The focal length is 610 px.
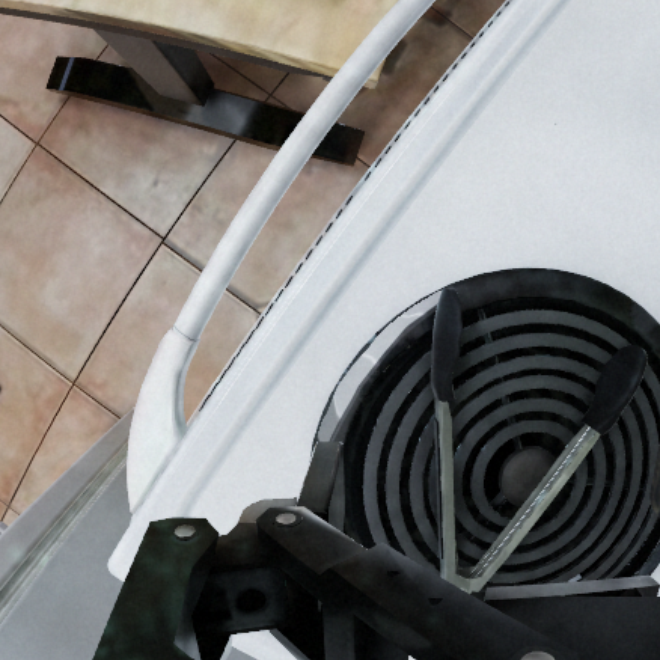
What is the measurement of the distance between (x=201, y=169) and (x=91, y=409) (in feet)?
1.746

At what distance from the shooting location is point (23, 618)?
19.66 inches

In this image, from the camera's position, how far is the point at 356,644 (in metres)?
0.085

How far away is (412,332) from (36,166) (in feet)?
3.603

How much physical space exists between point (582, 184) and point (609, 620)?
0.916 ft

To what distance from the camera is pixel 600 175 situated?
12.13 inches

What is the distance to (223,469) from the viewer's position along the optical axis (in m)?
0.321

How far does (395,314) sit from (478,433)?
0.077 metres

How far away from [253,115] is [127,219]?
0.327 metres

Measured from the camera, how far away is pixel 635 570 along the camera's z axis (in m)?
0.337

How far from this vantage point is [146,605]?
83 millimetres

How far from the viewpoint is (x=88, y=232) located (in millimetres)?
1152

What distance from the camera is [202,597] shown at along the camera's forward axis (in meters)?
0.102

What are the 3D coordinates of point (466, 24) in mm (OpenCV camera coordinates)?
(265, -627, 1119)

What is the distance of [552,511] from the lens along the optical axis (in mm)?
365

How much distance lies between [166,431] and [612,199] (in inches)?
11.87

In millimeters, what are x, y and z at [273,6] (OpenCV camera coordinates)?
(-52, -261, 448)

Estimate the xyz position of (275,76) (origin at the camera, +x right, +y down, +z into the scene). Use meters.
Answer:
(-0.117, -0.495, 1.125)
